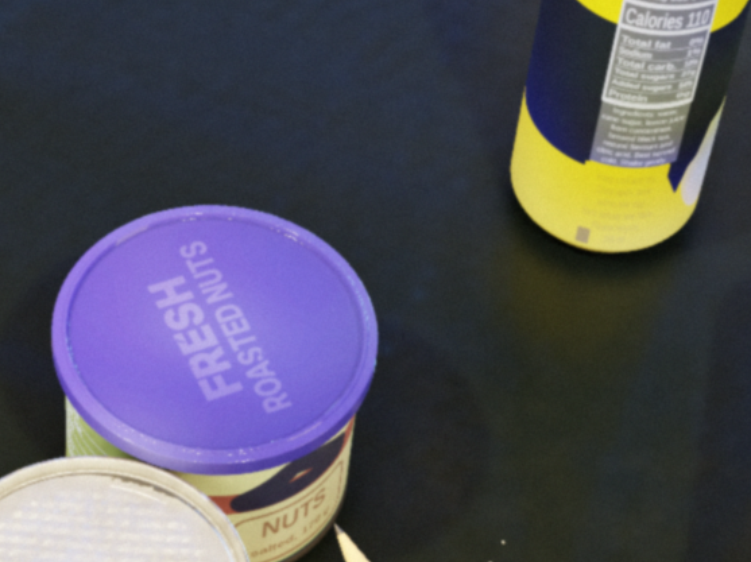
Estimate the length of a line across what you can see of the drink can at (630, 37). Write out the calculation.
Actual span ≈ 5.8 cm
Opposite edges: (538, 20), (735, 57)
Span in the image = √((735 - 538)² + (57 - 20)²) = 200 px
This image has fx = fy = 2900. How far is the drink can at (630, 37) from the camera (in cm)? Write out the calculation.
Distance = focal length · actual span / span in the image = 2900 · 5.8 / 200 = 84.1 cm
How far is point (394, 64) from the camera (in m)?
0.94
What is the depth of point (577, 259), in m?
0.90
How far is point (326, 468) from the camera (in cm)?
80.8
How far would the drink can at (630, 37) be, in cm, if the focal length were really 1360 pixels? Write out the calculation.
Distance = focal length · actual span / span in the image = 1360 · 5.8 / 200 = 39.4 cm
